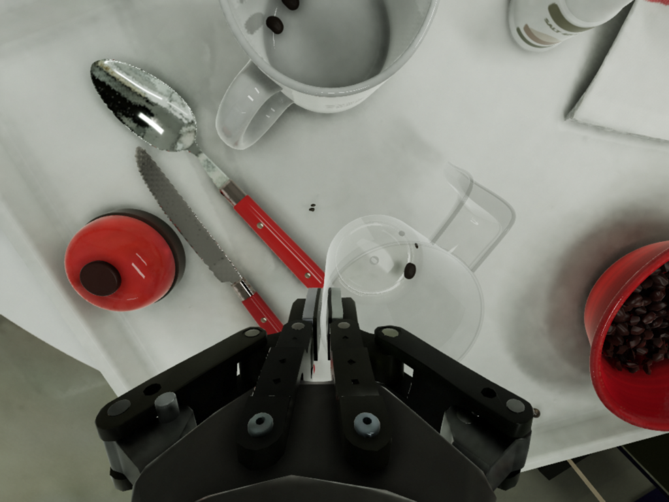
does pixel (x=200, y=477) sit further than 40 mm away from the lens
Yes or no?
yes
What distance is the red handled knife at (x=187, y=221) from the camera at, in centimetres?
Somewhere near 23.6 cm.
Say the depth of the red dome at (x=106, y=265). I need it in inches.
Roughly 8.0 in.
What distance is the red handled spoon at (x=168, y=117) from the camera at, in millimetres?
Around 214 mm.
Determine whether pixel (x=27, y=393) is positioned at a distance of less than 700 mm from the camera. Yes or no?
no
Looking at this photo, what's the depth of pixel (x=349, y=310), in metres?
About 0.161 m from the camera.
